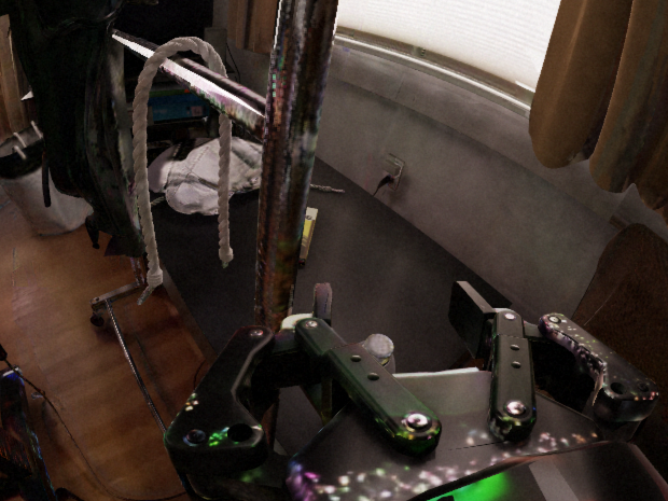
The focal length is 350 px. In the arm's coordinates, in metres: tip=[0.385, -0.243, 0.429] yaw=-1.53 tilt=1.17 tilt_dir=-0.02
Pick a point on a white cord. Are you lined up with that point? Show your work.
White cord: pixel (198, 49)
Going straight down, the gripper lands at: (309, 470)
Gap right in the image ≈ -0.144 m
Gap up in the image ≈ 0.169 m
Image right, in the arm's axes = (cos(yaw), sin(yaw)) = (cos(-1.53), sin(-1.53)) = (0.041, -0.999)
Image up, in the arm's axes = (-sin(yaw), cos(yaw)) = (0.999, 0.041)
Move = gap right × image right + gap up × image up = -0.144 × (0.041, -0.999) + 0.169 × (0.999, 0.041) = (0.163, 0.151) m
Target = tip + move = (0.385, -0.243) + (0.163, 0.151) = (0.548, -0.092) m
Length of the move = √(0.163² + 0.151²) = 0.222 m
Lined up (within 0.02 m)? 0.222 ≥ 0.02, so no
